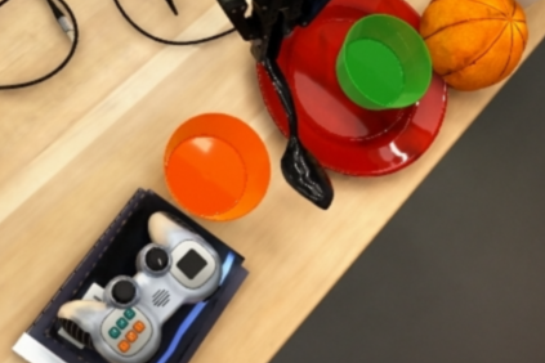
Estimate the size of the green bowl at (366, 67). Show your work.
Physical size ~ 12.0 cm
Edge pixels: (336, 61), (431, 61)
Size in pixels = 431 - 336 = 95 px
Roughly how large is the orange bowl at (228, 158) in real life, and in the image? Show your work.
Physical size ~ 11.8 cm
Edge pixels: (217, 113), (217, 221)
Size in pixels = 221 - 113 = 108 px
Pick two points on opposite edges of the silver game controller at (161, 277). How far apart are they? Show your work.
Physical size ~ 14.3 cm
Edge pixels: (90, 348), (202, 237)
Size in pixels = sqrt((202 - 90)**2 + (348 - 237)**2) = 158 px
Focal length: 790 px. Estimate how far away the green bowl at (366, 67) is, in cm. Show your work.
Distance = focal length * physical size / size in pixels = 790 * 12.0 / 95 = 99.8 cm
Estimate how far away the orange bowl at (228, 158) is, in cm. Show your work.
Distance = focal length * physical size / size in pixels = 790 * 11.8 / 108 = 86.3 cm
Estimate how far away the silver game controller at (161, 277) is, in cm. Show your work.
Distance = focal length * physical size / size in pixels = 790 * 14.3 / 158 = 71.5 cm
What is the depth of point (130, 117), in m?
0.872
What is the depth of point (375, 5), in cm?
100.0
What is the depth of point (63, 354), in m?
0.775
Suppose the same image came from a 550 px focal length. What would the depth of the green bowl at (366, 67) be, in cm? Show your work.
Distance = focal length * physical size / size in pixels = 550 * 12.0 / 95 = 69.5 cm
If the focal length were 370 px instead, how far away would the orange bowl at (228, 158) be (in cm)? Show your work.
Distance = focal length * physical size / size in pixels = 370 * 11.8 / 108 = 40.4 cm
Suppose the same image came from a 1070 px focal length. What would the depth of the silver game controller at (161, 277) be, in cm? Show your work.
Distance = focal length * physical size / size in pixels = 1070 * 14.3 / 158 = 96.8 cm
